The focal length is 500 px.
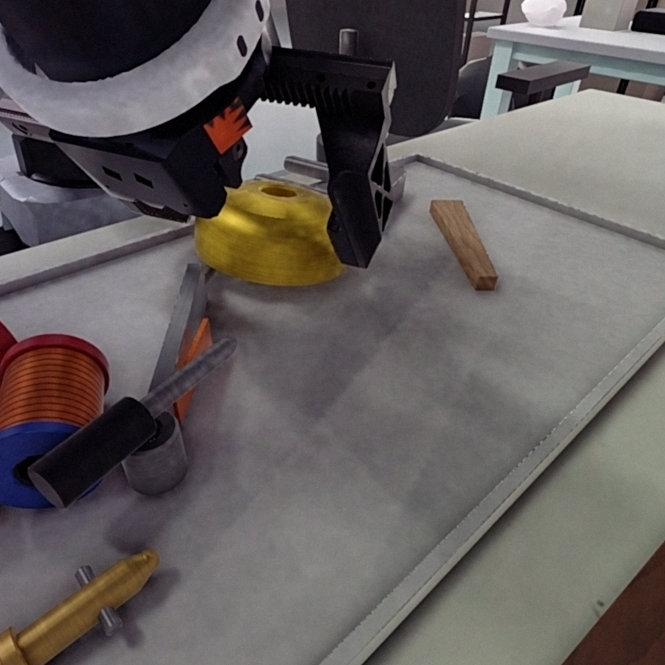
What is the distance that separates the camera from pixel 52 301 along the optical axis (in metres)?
0.204

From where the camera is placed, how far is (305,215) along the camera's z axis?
0.667 ft

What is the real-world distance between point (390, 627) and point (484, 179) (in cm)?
27.4

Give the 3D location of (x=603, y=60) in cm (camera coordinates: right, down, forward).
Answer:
(66.0, -66.1, 122.6)

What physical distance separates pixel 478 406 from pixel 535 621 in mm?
64

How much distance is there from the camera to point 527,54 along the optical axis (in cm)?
134.7

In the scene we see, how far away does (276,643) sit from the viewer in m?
0.107

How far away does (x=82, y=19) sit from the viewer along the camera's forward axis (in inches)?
3.67

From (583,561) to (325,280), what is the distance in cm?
13.4

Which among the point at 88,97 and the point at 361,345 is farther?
the point at 361,345

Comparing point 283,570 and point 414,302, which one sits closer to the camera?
point 283,570

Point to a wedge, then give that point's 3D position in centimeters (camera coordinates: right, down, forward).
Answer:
(460,238), at (6.2, -4.5, 24.2)

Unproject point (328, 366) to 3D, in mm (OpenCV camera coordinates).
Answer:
(-1, 12, 178)

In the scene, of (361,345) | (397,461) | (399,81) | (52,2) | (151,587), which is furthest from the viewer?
(399,81)

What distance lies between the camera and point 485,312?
207 mm

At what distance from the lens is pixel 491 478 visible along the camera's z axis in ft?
0.467

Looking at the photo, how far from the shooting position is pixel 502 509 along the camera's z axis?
0.134 metres

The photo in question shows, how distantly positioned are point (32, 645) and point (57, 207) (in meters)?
0.308

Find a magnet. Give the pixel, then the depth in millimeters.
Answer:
(310, 166), 296 millimeters
